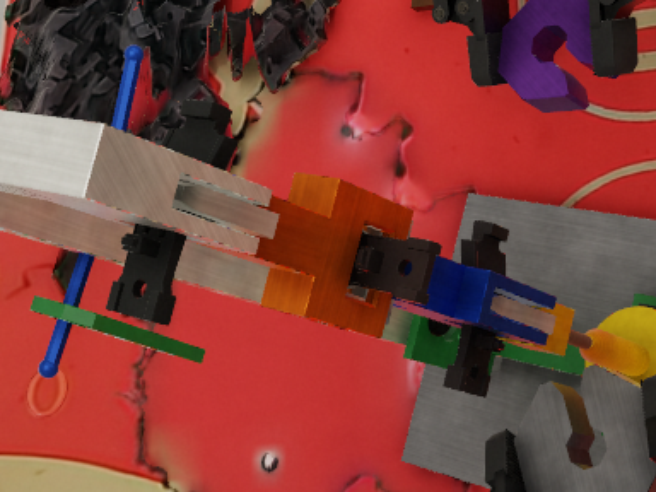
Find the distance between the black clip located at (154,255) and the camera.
30 cm

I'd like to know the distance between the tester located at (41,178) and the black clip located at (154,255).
4 cm

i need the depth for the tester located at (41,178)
27 cm

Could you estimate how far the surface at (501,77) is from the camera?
48 cm

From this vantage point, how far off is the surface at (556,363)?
56 cm

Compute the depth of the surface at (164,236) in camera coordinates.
30 cm

